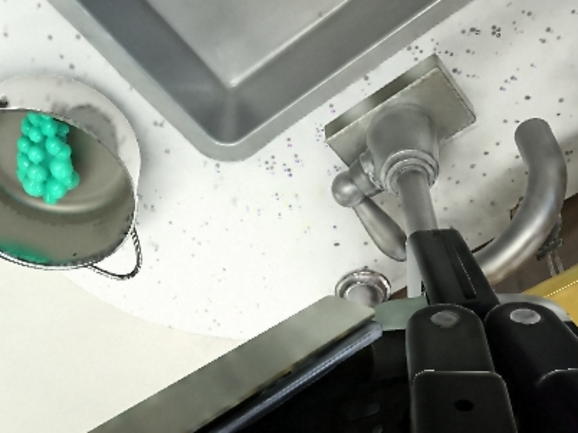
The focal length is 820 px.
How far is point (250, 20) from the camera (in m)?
0.58
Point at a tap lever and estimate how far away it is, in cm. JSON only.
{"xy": [390, 243], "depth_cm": 56.1}
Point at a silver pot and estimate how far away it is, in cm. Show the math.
Location: (16, 233)
Opposite edges: (27, 75), (30, 267)
Size in pixels = sqrt((30 - 27)**2 + (267 - 75)**2) = 192 px
Actual size ~ 13.1 cm
Distance from the camera = focal length * actual size / size in pixels = 820 * 13.1 / 192 = 55.9 cm
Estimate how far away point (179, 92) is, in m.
0.56
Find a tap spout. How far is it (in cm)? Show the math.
Location: (539, 143)
Opposite edges: (500, 281), (552, 130)
Size in pixels = sqrt((552 - 500)**2 + (281 - 130)**2) = 160 px
Actual size ~ 8.5 cm
Distance from the camera = focal length * actual size / size in pixels = 820 * 8.5 / 160 = 43.6 cm
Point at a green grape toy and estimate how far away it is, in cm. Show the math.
Location: (49, 156)
Opposite edges: (17, 157), (70, 159)
Size in pixels = sqrt((70 - 17)**2 + (159 - 157)**2) = 53 px
Actual size ~ 3.4 cm
Distance from the camera = focal length * actual size / size in pixels = 820 * 3.4 / 53 = 52.6 cm
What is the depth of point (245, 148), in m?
0.58
